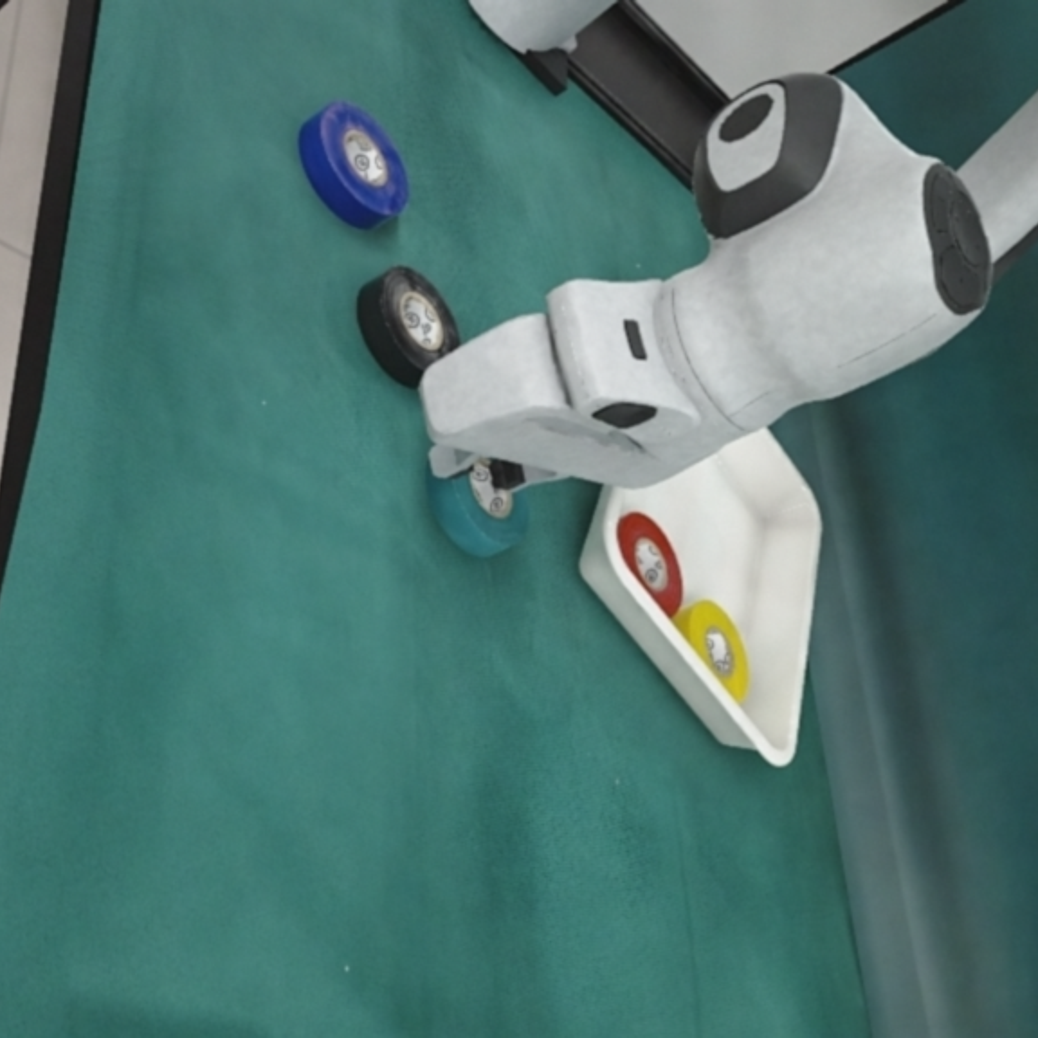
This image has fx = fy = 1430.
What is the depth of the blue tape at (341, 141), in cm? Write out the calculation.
Real size: about 7.4 cm
Edges: (317, 112), (388, 219)
Size in pixels = sqrt((388 - 317)^2 + (219 - 112)^2) = 128 px
Distance = focal length * real size / size in pixels = 1430 * 7.4 / 128 = 82.7 cm
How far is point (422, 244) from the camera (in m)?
0.907
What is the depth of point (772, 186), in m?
0.673
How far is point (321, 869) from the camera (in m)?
0.648
